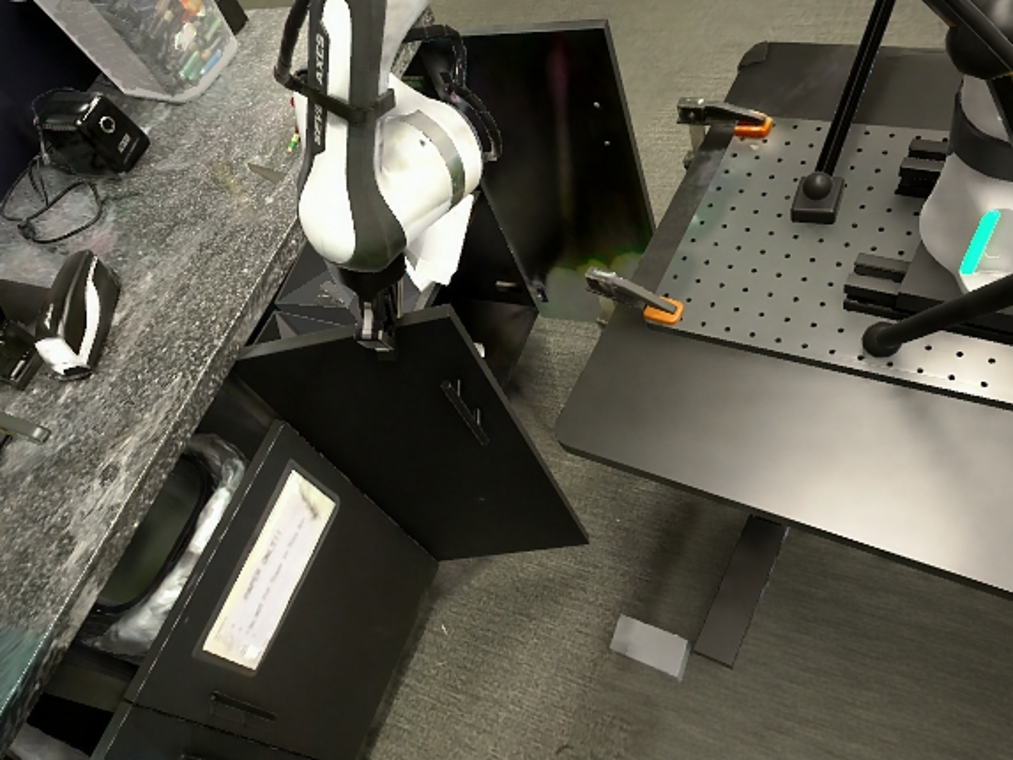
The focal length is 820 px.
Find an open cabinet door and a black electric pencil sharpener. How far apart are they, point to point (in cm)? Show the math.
Open cabinet door: at (455, 458), depth: about 124.4 cm
Black electric pencil sharpener: at (96, 147), depth: about 120.3 cm
Gap in the image plane: about 69.7 cm
Depth gap = 124.4 - 120.3 = 4.1 cm
Total distance = sqrt(gap in the image plane^2 + depth gap^2) = sqrt(69.7^2 + 4.1^2) = 69.8 cm
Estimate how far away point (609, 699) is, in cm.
148.3
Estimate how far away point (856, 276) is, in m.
0.762
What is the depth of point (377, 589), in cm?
143.2
